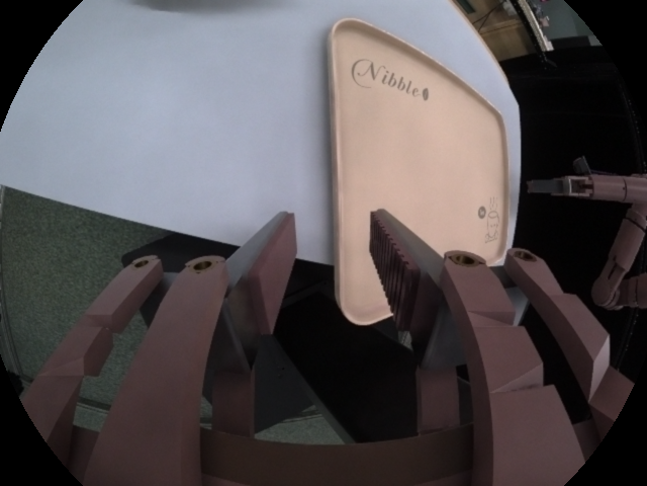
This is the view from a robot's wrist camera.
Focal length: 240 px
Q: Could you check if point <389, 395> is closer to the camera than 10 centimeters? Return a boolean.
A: false
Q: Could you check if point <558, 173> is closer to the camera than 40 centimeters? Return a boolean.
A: false
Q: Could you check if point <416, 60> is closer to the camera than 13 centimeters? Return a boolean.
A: false
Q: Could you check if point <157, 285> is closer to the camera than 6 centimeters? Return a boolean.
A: true
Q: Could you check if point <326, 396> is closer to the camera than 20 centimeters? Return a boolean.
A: false
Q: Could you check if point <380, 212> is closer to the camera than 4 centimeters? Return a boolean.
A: false
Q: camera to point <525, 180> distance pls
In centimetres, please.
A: 91.4 centimeters
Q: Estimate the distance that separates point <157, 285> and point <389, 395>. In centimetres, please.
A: 26.5 centimeters
